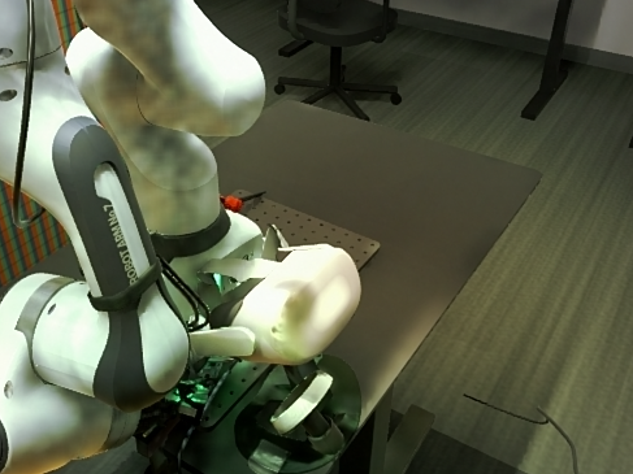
depth to the white vr headset located at (312, 283)	78.5 centimeters.
3D distance between the surface at (556, 298) and the white curved band located at (316, 386)	177.8 centimeters.
the surface at (364, 330) behind the white curved band located at (316, 386) (depth)	25.7 centimeters.
depth to the surface at (307, 159)	143.2 centimeters.
the white vr headset located at (312, 283) to the surface at (476, 349) dist	150.8 centimeters.
